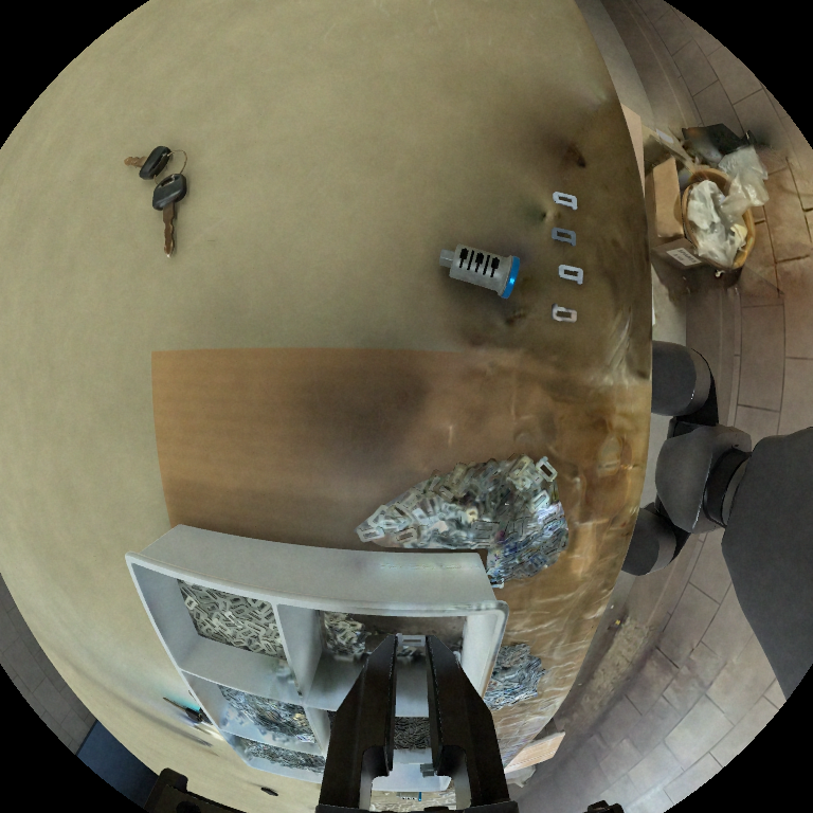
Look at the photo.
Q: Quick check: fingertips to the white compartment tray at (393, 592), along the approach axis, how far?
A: 0.9 centimetres
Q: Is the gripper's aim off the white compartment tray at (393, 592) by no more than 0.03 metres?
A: Yes
